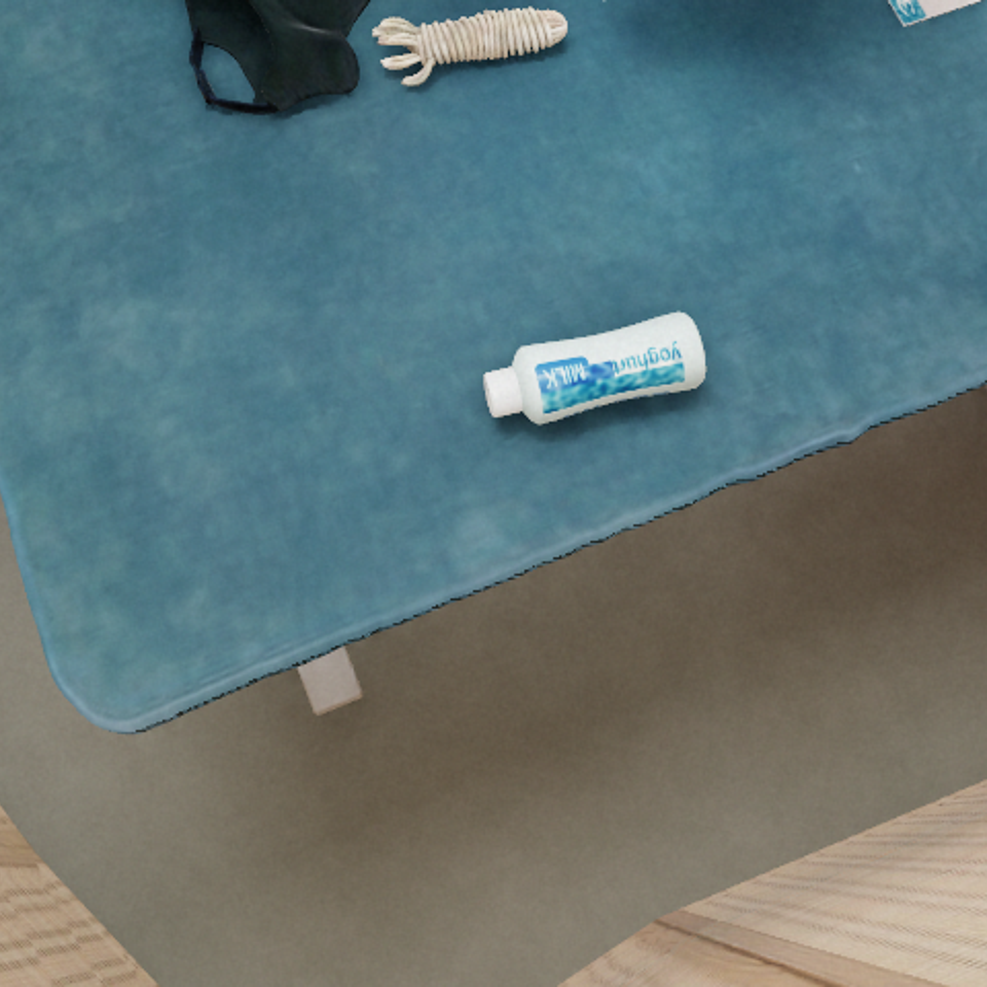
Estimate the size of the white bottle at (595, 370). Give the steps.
Physical size ≈ 15.0 cm
Opposite edges: (520, 388), (702, 345)
Apparent size = √((702 - 520)² + (388 - 345)²) = 187 px
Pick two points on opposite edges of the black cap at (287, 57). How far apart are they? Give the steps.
Physical size ≈ 15.0 cm
Opposite edges: (189, 57), (357, 57)
Apparent size = 357 - 189 = 168 px
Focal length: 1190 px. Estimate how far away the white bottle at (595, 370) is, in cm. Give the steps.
Distance from the camera = focal length · physical size / apparent size = 1190 · 15.0 / 187 = 95.5 cm
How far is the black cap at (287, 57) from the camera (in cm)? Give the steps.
Distance from the camera = focal length · physical size / apparent size = 1190 · 15.0 / 168 = 106.2 cm
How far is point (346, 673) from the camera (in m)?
1.631
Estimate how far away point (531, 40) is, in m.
1.076
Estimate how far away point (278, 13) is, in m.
1.038
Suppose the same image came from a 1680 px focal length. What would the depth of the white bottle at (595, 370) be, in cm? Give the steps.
Distance from the camera = focal length · physical size / apparent size = 1680 · 15.0 / 187 = 134.8 cm
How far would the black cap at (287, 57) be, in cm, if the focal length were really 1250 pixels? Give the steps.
Distance from the camera = focal length · physical size / apparent size = 1250 · 15.0 / 168 = 111.6 cm
